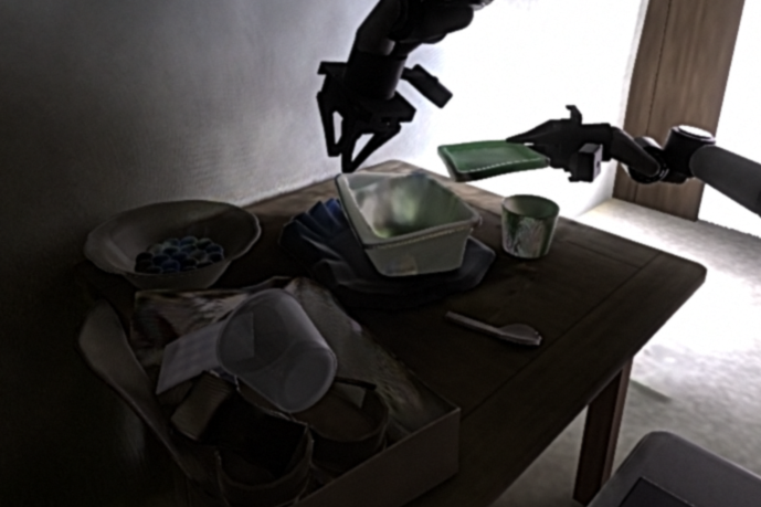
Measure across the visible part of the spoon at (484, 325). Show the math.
True span ≈ 10.8 cm
Edges: (445, 318), (541, 337)
Apparent span = √((541 - 445)² + (337 - 318)²) = 98 px
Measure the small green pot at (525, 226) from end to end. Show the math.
True span ≈ 7.0 cm
Edges: (502, 225), (555, 225)
Apparent span = 555 - 502 = 53 px
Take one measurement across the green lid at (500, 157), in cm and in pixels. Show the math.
True span ≈ 13.7 cm
Edges: (444, 164), (540, 153)
Apparent span = √((540 - 444)² + (164 - 153)²) = 97 px
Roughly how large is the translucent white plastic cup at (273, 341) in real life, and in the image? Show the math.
True span ≈ 10.3 cm
Edges: (230, 312), (331, 382)
Apparent span = √((331 - 230)² + (382 - 312)²) = 123 px
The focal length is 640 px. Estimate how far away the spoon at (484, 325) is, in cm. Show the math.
Distance from the camera = focal length × true span / apparent span = 640 × 10.8 / 98 = 70.5 cm
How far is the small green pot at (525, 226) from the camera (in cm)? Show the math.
Distance from the camera = focal length × true span / apparent span = 640 × 7.0 / 53 = 84.5 cm
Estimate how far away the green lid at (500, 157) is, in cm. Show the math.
Distance from the camera = focal length × true span / apparent span = 640 × 13.7 / 97 = 90.4 cm
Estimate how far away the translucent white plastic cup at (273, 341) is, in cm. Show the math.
Distance from the camera = focal length × true span / apparent span = 640 × 10.3 / 123 = 53.6 cm
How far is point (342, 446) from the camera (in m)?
0.479
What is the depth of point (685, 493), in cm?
79.2
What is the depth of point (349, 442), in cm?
47.6
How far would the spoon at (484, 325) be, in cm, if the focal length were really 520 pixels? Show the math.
Distance from the camera = focal length × true span / apparent span = 520 × 10.8 / 98 = 57.3 cm
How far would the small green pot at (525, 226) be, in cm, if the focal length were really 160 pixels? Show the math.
Distance from the camera = focal length × true span / apparent span = 160 × 7.0 / 53 = 21.1 cm
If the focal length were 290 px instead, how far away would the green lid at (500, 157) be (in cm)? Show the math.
Distance from the camera = focal length × true span / apparent span = 290 × 13.7 / 97 = 41.0 cm
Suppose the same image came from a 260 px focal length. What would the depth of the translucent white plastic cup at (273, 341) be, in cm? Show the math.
Distance from the camera = focal length × true span / apparent span = 260 × 10.3 / 123 = 21.8 cm
